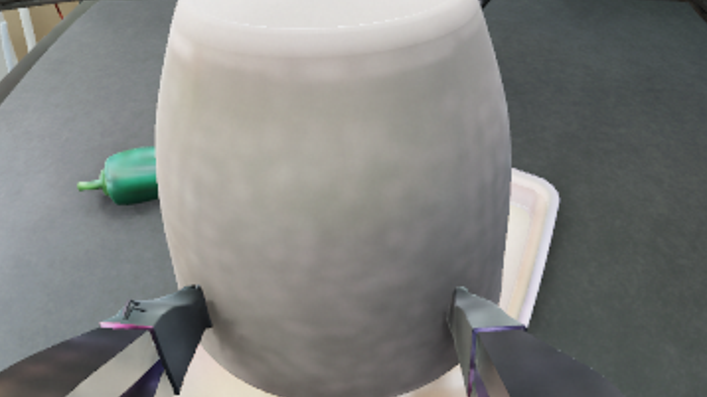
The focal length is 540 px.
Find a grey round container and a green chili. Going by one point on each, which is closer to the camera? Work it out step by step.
Grey round container: pixel (388, 149), depth ≈ 11.7 cm
Green chili: pixel (133, 172), depth ≈ 28.4 cm
Comparison: 11.7 < 28.4
Answer: grey round container
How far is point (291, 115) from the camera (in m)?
0.11
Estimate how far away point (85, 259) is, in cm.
26.2
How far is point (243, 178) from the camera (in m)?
0.12
